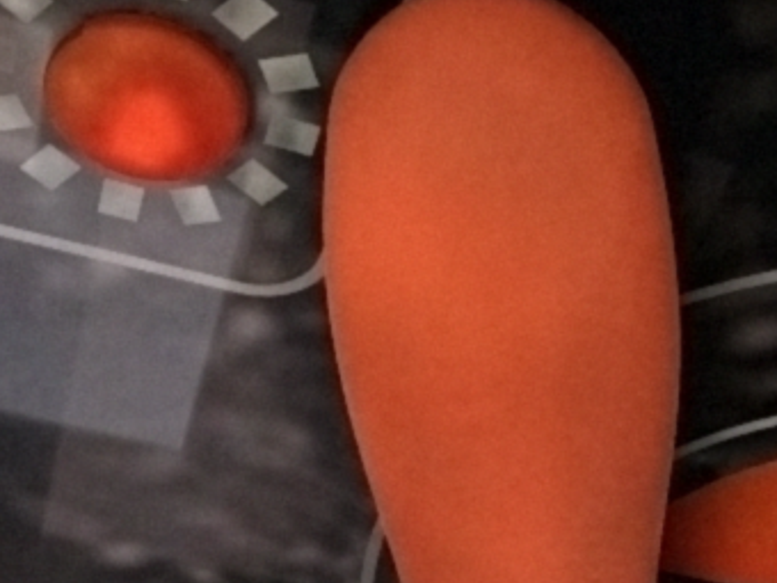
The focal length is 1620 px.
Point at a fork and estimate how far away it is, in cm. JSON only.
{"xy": [529, 286], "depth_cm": 9.8}
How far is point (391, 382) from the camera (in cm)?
10.4
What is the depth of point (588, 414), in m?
0.103
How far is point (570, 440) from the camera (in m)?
0.104
